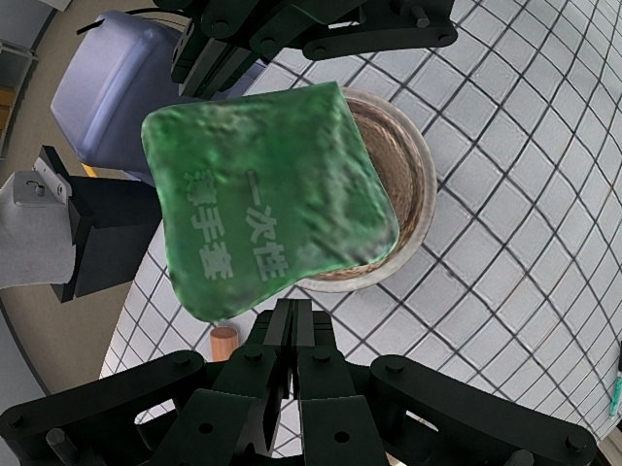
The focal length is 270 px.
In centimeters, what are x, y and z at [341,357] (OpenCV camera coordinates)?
(0.8, 3.2, 6.5)

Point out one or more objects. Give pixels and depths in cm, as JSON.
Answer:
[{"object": "green plastic packet", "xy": [287, 191], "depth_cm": 10.2}]

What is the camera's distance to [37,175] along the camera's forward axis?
273 mm

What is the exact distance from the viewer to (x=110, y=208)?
0.346 m

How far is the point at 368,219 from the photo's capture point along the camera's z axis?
11.7 centimetres

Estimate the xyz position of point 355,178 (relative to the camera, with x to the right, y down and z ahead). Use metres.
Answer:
(0.019, -0.024, 0.117)

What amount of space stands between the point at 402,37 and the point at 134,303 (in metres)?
0.354

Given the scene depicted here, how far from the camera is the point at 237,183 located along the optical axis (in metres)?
0.095

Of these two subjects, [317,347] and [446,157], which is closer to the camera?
[317,347]

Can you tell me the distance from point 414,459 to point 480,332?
202 millimetres

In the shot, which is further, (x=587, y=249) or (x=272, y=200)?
(x=587, y=249)

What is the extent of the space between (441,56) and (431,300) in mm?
213

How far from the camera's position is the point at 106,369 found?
31.3cm

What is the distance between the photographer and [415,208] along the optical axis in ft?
0.557

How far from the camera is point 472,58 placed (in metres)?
0.180

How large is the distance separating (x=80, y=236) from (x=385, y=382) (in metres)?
0.396

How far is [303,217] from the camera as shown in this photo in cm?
10.4

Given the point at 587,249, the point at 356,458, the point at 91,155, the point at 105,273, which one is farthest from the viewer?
the point at 105,273
